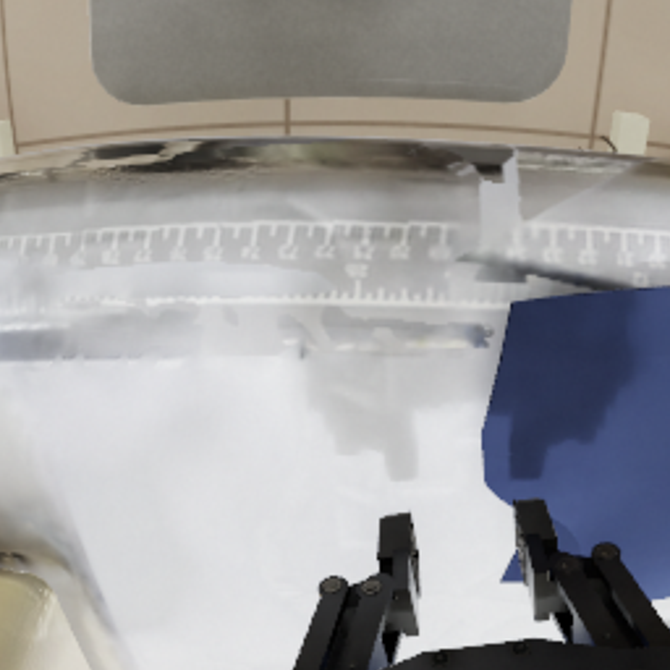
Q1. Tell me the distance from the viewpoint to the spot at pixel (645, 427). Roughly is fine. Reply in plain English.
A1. Relative to the camera, the spot at pixel (645, 427) sits at a depth of 17 centimeters.

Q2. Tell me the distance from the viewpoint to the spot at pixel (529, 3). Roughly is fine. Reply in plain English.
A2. Relative to the camera, the spot at pixel (529, 3) sits at a depth of 55 centimeters.

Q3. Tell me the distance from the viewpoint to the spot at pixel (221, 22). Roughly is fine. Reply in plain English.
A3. Relative to the camera, the spot at pixel (221, 22) sits at a depth of 58 centimeters.

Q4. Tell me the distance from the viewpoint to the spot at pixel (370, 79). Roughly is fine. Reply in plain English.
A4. Relative to the camera, the spot at pixel (370, 79) sits at a depth of 59 centimeters.

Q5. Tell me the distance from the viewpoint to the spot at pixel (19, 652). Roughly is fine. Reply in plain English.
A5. Relative to the camera, the spot at pixel (19, 652) sits at a depth of 17 centimeters.

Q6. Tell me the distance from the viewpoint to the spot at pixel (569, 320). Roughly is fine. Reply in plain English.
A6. Relative to the camera, the spot at pixel (569, 320) sits at a depth of 16 centimeters.

